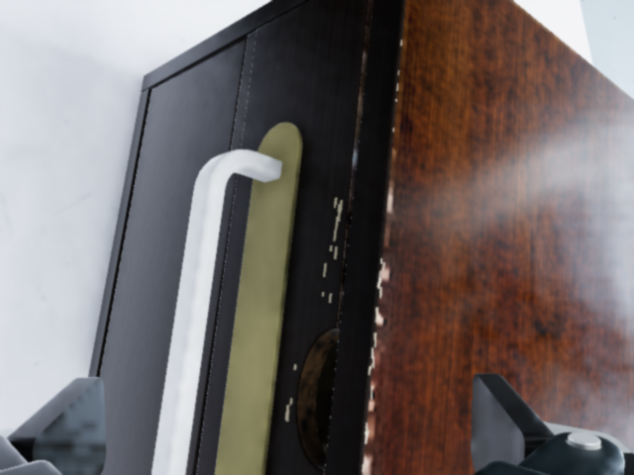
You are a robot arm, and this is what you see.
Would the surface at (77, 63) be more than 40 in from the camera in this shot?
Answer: Nope
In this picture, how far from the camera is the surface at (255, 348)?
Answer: It's 9.7 in away.
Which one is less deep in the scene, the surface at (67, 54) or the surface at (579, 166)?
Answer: That would be the surface at (579, 166).
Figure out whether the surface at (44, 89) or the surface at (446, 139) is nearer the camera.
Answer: It's the surface at (446, 139).
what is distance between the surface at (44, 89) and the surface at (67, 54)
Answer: About 1.0 in, straight-line.
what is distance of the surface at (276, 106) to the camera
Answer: Depth: 10.8 in.
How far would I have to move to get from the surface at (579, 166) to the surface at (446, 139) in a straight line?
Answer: I'd say 3.9 in.
